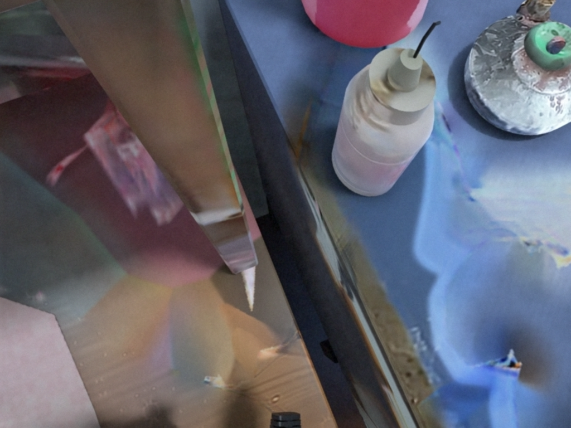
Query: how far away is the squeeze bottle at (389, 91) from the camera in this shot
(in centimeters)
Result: ~17 cm.
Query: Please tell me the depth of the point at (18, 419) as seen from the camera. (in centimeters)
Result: ~26 cm.
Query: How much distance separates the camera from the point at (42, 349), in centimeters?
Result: ~27 cm.
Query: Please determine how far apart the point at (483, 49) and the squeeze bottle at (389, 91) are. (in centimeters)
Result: ~12 cm.
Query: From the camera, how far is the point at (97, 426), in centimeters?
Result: ~26 cm.
